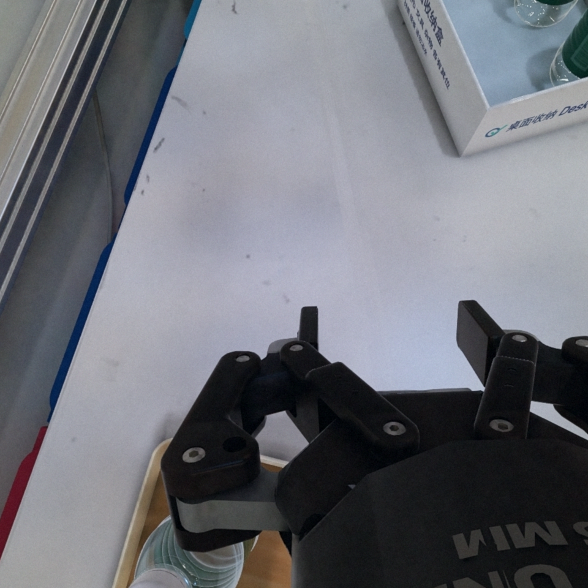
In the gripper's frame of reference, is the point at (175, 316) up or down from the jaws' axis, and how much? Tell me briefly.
Go 9.4 centimetres down.
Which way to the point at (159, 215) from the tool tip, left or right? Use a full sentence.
The side of the gripper that the point at (159, 215) is on is the left.
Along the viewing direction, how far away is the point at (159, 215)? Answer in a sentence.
The camera's distance to the point at (159, 215) comes out to 47.0 centimetres.
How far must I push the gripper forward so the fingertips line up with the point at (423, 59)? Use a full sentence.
The gripper's remaining advance to be level with the point at (423, 59) is 35.5 centimetres.
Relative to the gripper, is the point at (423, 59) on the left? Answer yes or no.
no
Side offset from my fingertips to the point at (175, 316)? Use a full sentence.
To be in line with the point at (175, 316), the fingertips should slide 16.7 centimetres left.
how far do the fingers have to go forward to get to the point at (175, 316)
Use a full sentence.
Only counting the approach direction, the point at (175, 316) is forward of the fingertip plane by 21.2 centimetres.
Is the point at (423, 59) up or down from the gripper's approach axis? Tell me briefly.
It's up in the gripper's frame.
